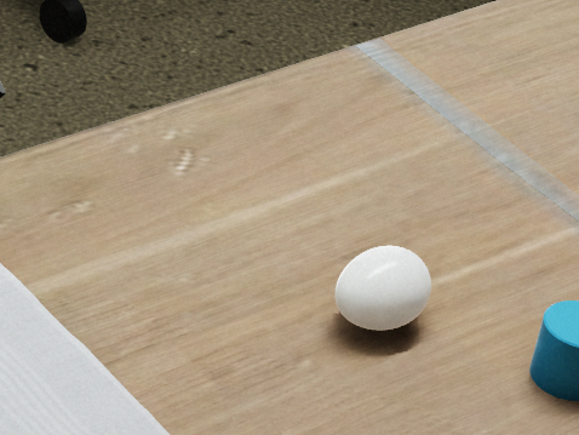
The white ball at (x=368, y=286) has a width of 5 centimetres.
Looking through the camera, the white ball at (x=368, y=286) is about 167 centimetres away.
